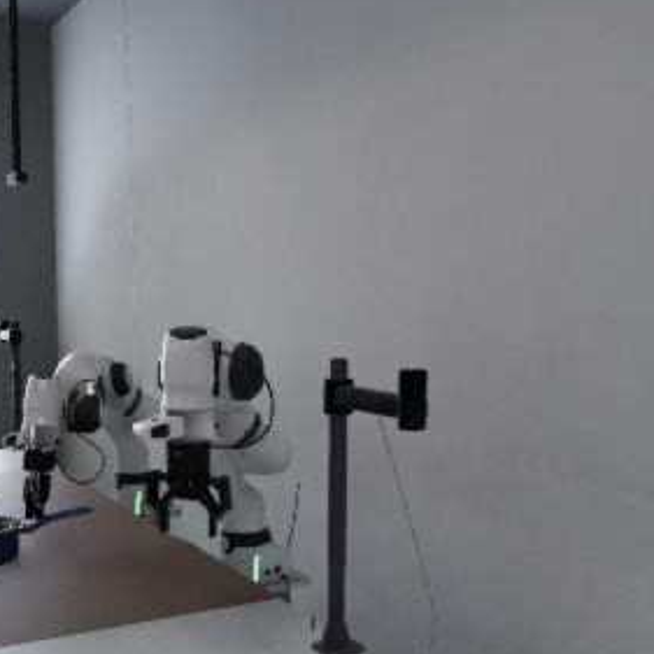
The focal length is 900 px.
Q1. What depth would a depth sensor at the camera report for the surface at (250,636)? (in feet) A rough figure will do. Reply in plain English.
A1. Looks like 5 feet.

Q2. Estimate the camera's range to the surface at (75,413). (in feet) A rough figure will do. Reply in plain English.
A2. That's 7 feet.

Q3. nearer the camera? the surface at (171,576) or the surface at (329,641)
Reply in plain English.
A3. The surface at (329,641) is closest.

Q4. I'd like the distance from the camera to the surface at (212,482). (in feet) A rough figure will do. Reply in plain English.
A4. Somewhere near 5 feet.

Q5. Give the depth of the surface at (210,617) relative to the camera. (in feet) A rough figure will do. Reply in plain English.
A5. It's 6 feet away.

Q6. Could you estimate how far the surface at (129,450) is from the camera? (in feet) A rough figure will do. Reply in plain English.
A6. 9 feet.

